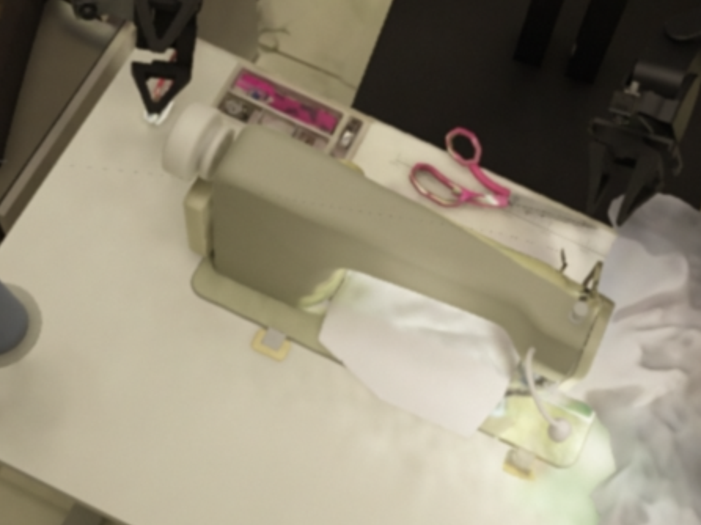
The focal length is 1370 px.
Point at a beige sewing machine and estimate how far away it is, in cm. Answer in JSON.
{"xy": [258, 253], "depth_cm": 149.0}
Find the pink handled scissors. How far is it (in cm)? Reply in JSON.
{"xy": [527, 203], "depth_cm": 164.8}
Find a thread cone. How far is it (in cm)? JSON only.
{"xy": [5, 329], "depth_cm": 133.2}
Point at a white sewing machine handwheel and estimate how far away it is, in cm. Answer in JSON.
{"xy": [189, 145], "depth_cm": 140.3}
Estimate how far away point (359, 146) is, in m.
1.665
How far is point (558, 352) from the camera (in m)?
1.374
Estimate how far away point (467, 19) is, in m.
2.384
